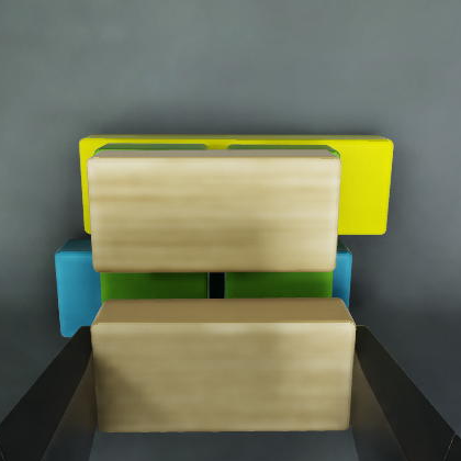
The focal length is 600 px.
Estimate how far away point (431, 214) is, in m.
0.182
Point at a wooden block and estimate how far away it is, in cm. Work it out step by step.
Position in the image: (278, 380)
Endpoints: (94, 365), (353, 363)
Apparent span = √((353 − 94)² + (365 − 363)²) = 259 px
True span ≈ 5.5 cm
Distance from the camera = focal length × true span ÷ apparent span = 600 × 5.5 ÷ 259 = 12.7 cm
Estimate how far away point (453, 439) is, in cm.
10.4
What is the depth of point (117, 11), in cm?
16.5
